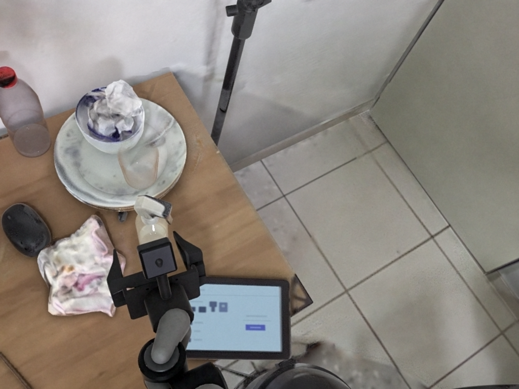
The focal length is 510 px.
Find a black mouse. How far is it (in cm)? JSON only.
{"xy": [30, 224], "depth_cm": 83.7}
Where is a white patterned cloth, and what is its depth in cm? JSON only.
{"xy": [78, 277], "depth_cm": 82.0}
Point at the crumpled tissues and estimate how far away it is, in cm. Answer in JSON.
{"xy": [108, 112], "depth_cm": 87.6}
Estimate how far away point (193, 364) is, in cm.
83.1
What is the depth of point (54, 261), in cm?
82.5
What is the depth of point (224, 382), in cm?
60.4
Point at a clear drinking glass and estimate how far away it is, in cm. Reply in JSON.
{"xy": [143, 159], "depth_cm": 92.8}
